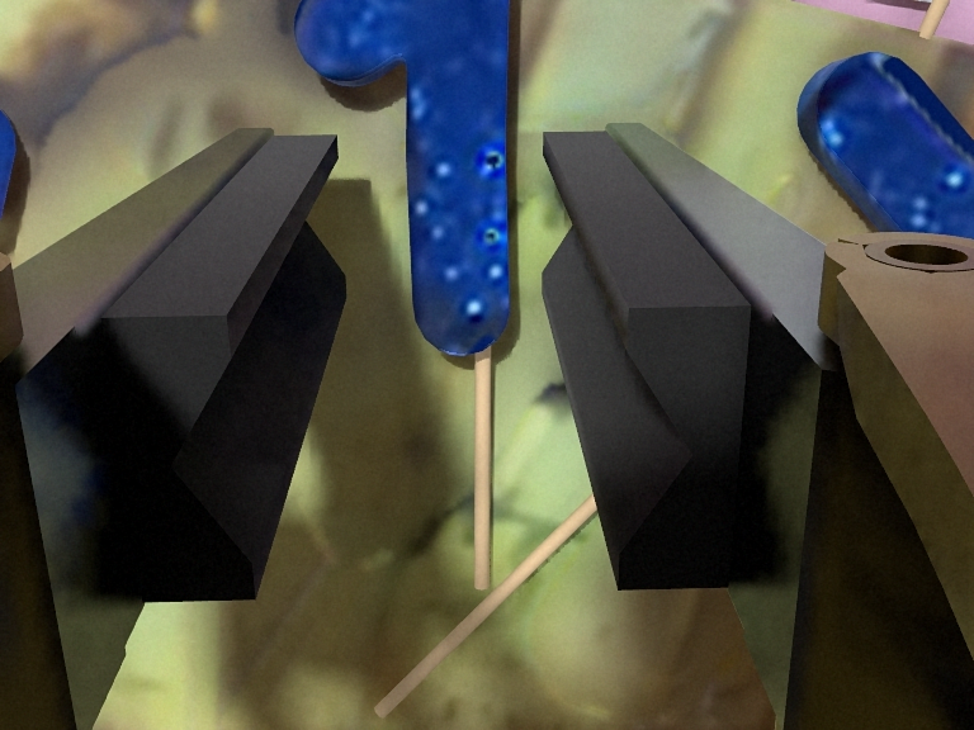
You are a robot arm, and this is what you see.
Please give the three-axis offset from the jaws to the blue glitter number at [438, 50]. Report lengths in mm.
left by 0; up by 19; forward by 7
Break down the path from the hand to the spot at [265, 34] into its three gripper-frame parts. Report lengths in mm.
left by 22; up by 20; forward by 16
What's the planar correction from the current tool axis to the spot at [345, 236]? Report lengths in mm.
left by 13; down by 5
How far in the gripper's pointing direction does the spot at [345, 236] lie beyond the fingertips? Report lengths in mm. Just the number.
11
